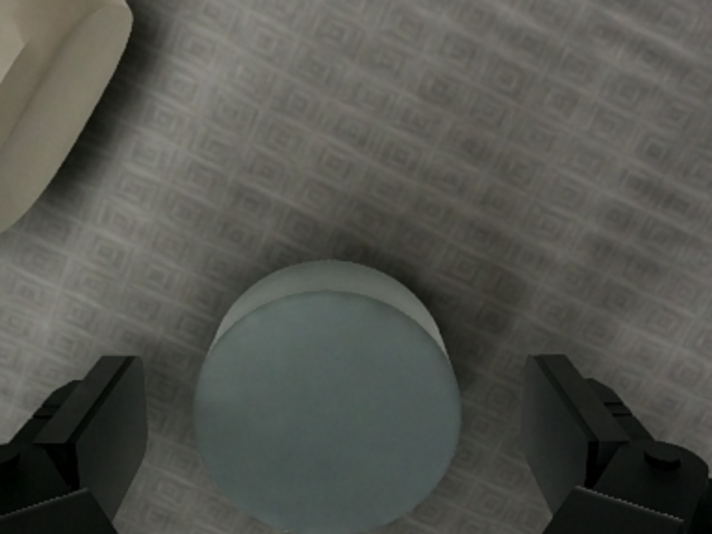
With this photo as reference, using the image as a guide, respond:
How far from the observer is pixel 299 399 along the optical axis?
0.139 metres

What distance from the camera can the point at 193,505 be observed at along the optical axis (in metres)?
0.170

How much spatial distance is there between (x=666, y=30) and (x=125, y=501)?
0.153m

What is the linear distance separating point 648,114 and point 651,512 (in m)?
0.090

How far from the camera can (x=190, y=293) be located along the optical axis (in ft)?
0.512

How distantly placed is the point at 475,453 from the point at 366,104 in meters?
0.082

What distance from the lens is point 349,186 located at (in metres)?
0.150

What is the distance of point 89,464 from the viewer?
0.381 ft

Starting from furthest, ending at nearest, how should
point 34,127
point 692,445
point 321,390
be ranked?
1. point 692,445
2. point 321,390
3. point 34,127

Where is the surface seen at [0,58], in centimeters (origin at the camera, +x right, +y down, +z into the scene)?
(-4.8, -2.8, 9.9)

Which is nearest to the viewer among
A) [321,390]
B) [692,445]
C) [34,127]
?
[34,127]

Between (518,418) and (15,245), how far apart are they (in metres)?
0.114

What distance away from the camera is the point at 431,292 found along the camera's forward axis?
0.515 ft

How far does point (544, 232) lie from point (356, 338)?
0.048 metres

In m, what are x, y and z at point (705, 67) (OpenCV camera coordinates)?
(0.069, -0.040, 0.145)

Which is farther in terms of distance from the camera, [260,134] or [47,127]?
[260,134]

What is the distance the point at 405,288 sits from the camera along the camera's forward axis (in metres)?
0.155

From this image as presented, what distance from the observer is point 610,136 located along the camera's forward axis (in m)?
0.149

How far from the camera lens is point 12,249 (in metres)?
0.153

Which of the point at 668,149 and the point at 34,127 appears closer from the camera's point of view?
the point at 34,127

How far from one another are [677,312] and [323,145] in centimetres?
8.4

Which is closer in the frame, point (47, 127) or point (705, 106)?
point (47, 127)

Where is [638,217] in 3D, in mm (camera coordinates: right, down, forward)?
(59, -10, 153)
